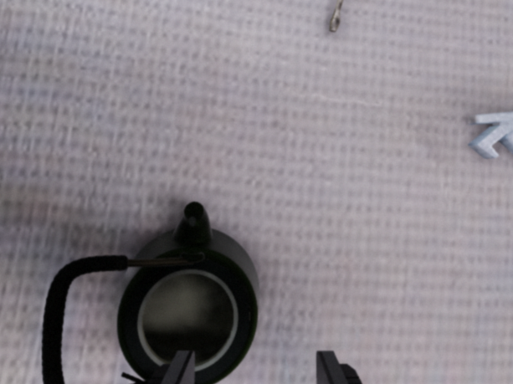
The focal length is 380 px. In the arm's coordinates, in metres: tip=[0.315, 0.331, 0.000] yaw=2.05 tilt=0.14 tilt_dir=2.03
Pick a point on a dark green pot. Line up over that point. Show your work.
Dark green pot: pixel (182, 307)
Spot straight below the gripper: (239, 313)
Error right in the picture ≈ -0.036 m
Error up in the picture ≈ -0.012 m
Picture right, in the arm's axes = (cos(yaw), sin(yaw)) = (cos(2.05), sin(2.05)) = (-0.461, 0.887)
Picture up, in the arm's axes = (-sin(yaw), cos(yaw)) = (-0.887, -0.461)
Move = error right · picture right + error up · picture up = -0.036 · (-0.461, 0.887) + (-0.012) · (-0.887, -0.461) = (0.027, -0.026) m
Goal = tip + move = (0.315, 0.331) + (0.027, -0.026) = (0.342, 0.305) m
Length of the move = √(0.027² + (-0.026)²) = 0.037 m
Lined up before moving (within 0.02 m)? 0.037 ≥ 0.02, so no
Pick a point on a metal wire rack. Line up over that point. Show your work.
Metal wire rack: pixel (506, 122)
Spot straight below the gripper: (239, 313)
Error right in the picture ≈ 0.229 m
Error up in the picture ≈ 0.128 m
Picture right, in the arm's axes = (cos(yaw), sin(yaw)) = (cos(2.05), sin(2.05)) = (-0.461, 0.887)
Picture up, in the arm's axes = (-sin(yaw), cos(yaw)) = (-0.887, -0.461)
Move = error right · picture right + error up · picture up = 0.229 · (-0.461, 0.887) + 0.128 · (-0.887, -0.461) = (-0.219, 0.144) m
Goal = tip + move = (0.315, 0.331) + (-0.219, 0.144) = (0.096, 0.475) m
Length of the move = √((-0.219)² + 0.144²) = 0.262 m
Lined up before moving (within 0.02 m)? 0.262 ≥ 0.02, so no
